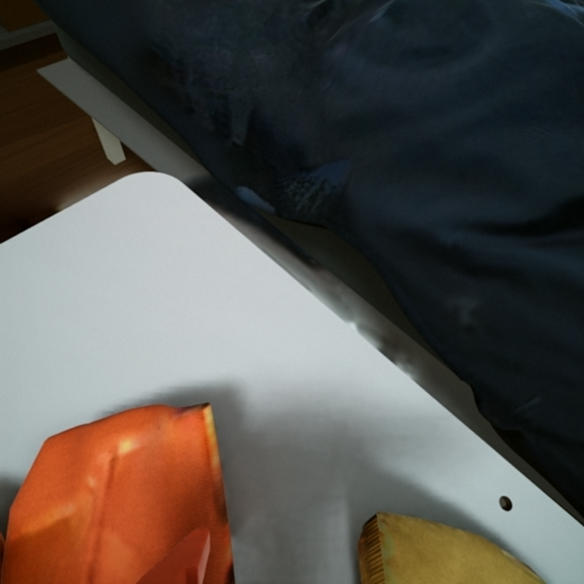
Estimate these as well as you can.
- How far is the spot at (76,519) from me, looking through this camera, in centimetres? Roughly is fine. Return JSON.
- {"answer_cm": 13}
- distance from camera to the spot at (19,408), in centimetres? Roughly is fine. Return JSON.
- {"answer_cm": 20}
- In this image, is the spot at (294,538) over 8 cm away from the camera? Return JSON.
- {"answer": true}
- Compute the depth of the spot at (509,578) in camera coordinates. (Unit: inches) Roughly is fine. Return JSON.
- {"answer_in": 6}
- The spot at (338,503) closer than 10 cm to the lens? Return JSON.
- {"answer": false}
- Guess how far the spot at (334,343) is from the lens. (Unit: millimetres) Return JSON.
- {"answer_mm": 234}
